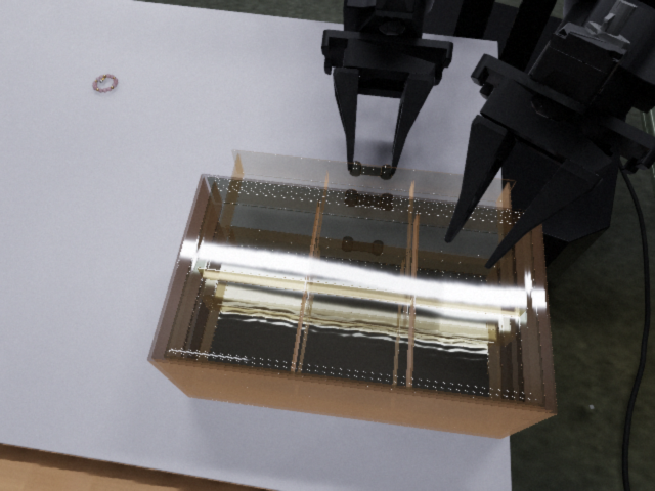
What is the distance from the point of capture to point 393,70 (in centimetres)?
37.3

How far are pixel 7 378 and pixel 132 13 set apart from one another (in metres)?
0.433

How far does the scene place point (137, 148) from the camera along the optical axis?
1.581 feet

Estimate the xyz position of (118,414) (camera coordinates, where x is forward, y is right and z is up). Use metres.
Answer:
(0.360, -0.155, -0.125)

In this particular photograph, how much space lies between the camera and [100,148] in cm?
48.1

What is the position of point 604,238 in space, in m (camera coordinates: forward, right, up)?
(1.133, 0.643, 0.015)

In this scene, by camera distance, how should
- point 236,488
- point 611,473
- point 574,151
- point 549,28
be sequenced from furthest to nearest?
point 549,28 > point 611,473 > point 236,488 > point 574,151

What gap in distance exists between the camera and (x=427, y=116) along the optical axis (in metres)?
0.509

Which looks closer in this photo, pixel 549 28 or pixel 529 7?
pixel 529 7

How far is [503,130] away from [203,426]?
0.934ft

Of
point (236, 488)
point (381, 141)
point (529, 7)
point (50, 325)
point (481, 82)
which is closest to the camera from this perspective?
point (481, 82)

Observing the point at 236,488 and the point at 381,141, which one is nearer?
the point at 236,488

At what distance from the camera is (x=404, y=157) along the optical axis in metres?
0.482

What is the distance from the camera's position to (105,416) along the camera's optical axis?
14.14 inches

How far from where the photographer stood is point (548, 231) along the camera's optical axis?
856mm

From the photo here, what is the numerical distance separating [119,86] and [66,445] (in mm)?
361

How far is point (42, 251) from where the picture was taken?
0.425m

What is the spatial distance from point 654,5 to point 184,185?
0.375 m

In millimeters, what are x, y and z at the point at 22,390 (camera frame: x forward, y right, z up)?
(367, -230, -109)

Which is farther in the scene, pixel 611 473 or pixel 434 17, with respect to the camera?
pixel 434 17

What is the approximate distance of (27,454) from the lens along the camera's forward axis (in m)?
0.365

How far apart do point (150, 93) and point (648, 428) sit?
1035 mm

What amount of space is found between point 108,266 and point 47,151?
5.99 inches
